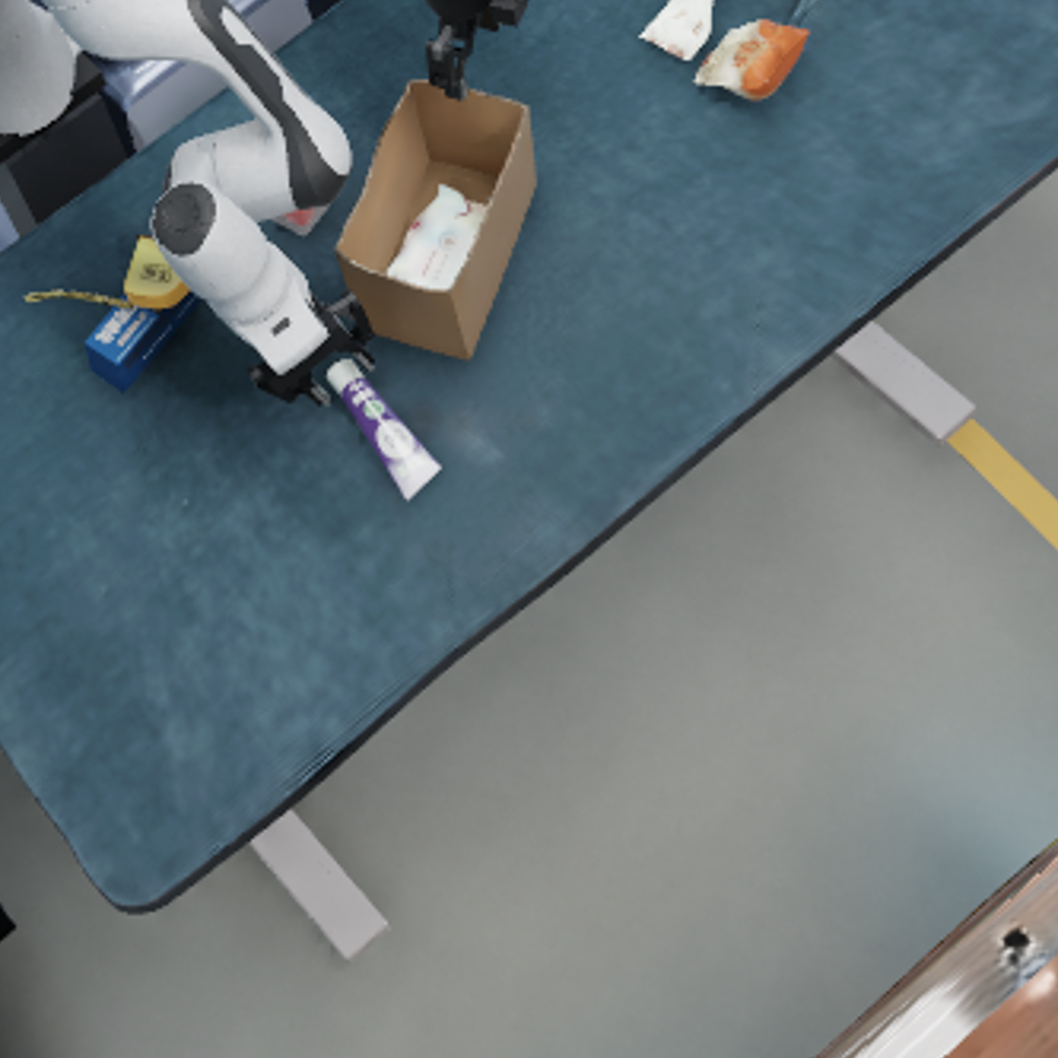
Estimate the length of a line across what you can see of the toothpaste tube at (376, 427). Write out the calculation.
Actual size: about 13.3 cm
Endpoints: (343, 388), (424, 482)
Size in the image = sqrt((424 - 343)^2 + (482 - 388)^2) = 124 px
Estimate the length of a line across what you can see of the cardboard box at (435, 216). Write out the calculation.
Actual size: about 27.7 cm
Endpoints: (390, 337), (482, 92)
Size in the image = sqrt((482 - 390)^2 + (337 - 92)^2) = 262 px
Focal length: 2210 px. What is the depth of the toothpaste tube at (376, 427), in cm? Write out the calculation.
Depth = focal length * actual size / size in the image = 2210 * 13.3 / 124 = 237.0 cm
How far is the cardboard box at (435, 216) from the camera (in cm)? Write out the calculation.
Depth = focal length * actual size / size in the image = 2210 * 27.7 / 262 = 233.7 cm
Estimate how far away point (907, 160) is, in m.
2.36
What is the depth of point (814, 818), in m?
2.77
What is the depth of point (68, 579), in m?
2.31
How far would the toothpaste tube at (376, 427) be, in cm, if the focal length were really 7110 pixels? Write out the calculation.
Depth = focal length * actual size / size in the image = 7110 * 13.3 / 124 = 762.6 cm
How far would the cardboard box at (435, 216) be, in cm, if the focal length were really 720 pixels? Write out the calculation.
Depth = focal length * actual size / size in the image = 720 * 27.7 / 262 = 76.1 cm
